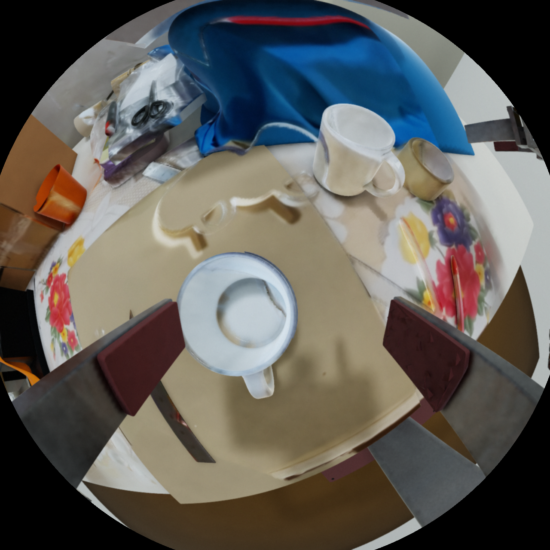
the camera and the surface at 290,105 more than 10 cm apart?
yes
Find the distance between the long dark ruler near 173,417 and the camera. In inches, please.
Looks like 7.5 in.
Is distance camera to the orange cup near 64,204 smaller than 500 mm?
yes
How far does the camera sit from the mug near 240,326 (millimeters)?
207 mm from the camera.
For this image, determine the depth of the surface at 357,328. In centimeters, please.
Looks like 20.7 cm.
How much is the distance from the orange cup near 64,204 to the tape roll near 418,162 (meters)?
~0.590 m
